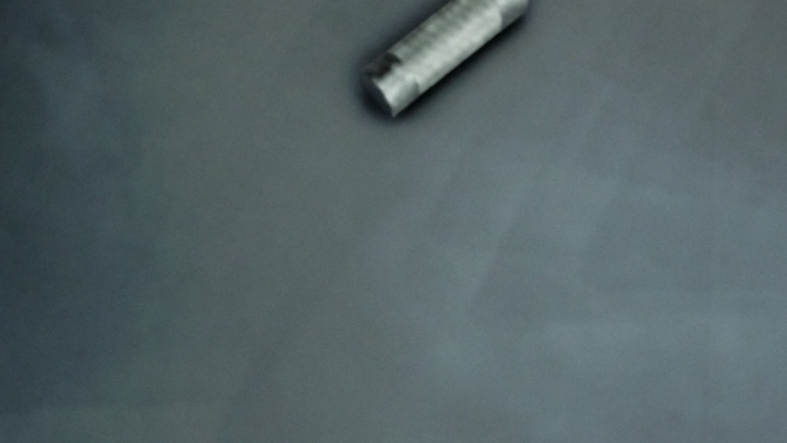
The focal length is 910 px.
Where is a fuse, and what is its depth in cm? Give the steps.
Pixel: (462, 35)
Edges: (428, 19), (460, 61)
Apparent size = √((460 − 428)² + (61 − 19)²) = 53 px
Actual size ≈ 1.4 cm
Distance from the camera = focal length × actual size ÷ apparent size = 910 × 1.4 ÷ 53 = 24.0 cm
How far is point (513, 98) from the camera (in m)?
0.25
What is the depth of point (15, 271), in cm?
24.0
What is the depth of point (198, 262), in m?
0.24
